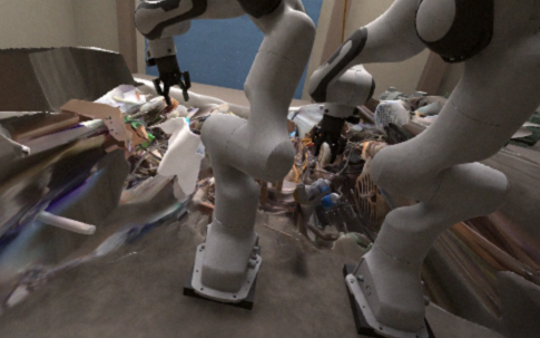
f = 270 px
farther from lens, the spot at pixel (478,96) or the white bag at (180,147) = The white bag at (180,147).
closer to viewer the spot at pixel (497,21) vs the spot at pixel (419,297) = The spot at pixel (497,21).
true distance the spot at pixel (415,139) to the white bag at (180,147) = 60.8 centimeters.
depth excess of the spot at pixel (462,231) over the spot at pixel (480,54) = 43.3 centimeters.
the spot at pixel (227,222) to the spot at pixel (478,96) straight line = 51.9 centimeters.
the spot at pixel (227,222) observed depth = 65.3 centimeters.
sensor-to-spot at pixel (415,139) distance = 58.9 centimeters.
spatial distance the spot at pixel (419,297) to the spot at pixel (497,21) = 55.1 centimeters.
